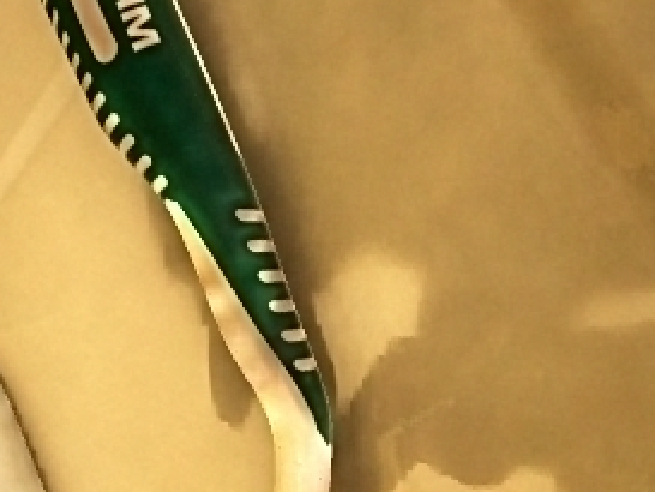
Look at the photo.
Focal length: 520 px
[INFO] depth reading for the spot at pixel (169, 428): 13.4 cm
[INFO] measured depth of the spot at pixel (459, 476): 9.7 cm
[INFO] camera depth of the spot at pixel (464, 246): 9.0 cm
[INFO] distance from camera to the spot at pixel (514, 250): 8.7 cm
[INFO] distance camera to the spot at pixel (433, 294): 9.4 cm
[INFO] camera depth of the spot at pixel (101, 488): 15.5 cm
[INFO] the spot at pixel (125, 471) camera depth: 14.7 cm
